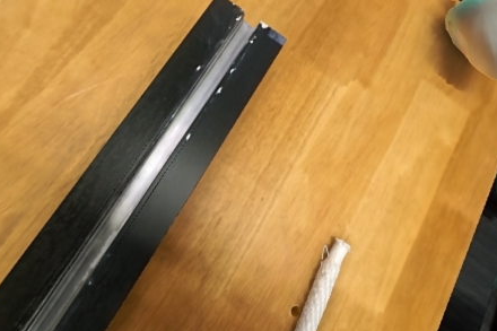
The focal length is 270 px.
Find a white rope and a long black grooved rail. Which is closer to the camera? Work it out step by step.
White rope: at (325, 285), depth ≈ 24.5 cm
Long black grooved rail: at (97, 228), depth ≈ 17.6 cm
Compare the depths: 17.6 < 24.5
Closer to the camera: long black grooved rail
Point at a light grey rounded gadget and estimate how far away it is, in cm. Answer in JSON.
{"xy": [480, 32], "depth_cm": 27.8}
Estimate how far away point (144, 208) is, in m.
0.182
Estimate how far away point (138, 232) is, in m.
0.179
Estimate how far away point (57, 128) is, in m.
0.229
